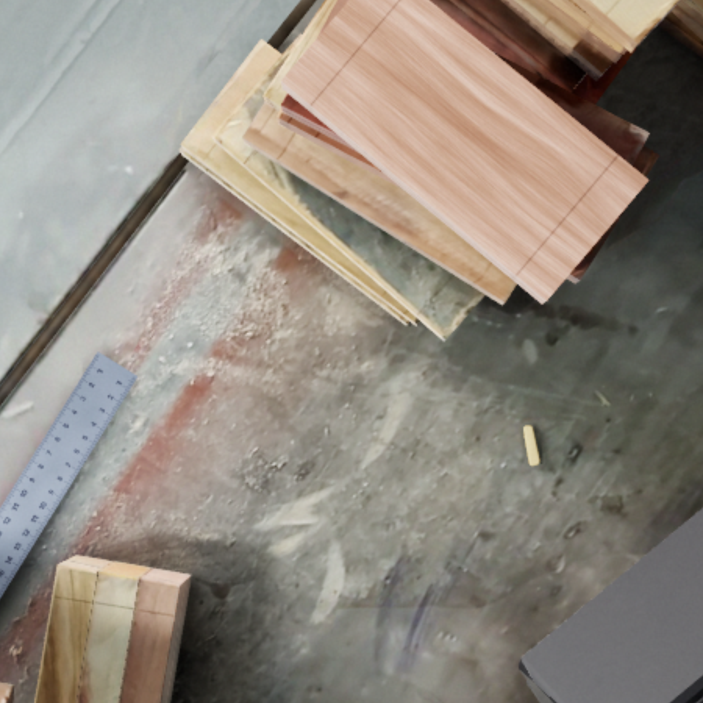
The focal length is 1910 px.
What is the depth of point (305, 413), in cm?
119.0
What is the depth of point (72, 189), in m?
1.206
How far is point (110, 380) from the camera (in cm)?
119.7
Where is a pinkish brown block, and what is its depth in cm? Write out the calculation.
Pixel: (566, 186)
Opposite edges: (330, 21), (596, 243)
Size in pixels = √((596 − 330)² + (243 − 21)²) = 346 px
Physical size ≈ 17.7 cm
Distance = focal length × physical size ÷ size in pixels = 1910 × 17.7 ÷ 346 = 97.7 cm
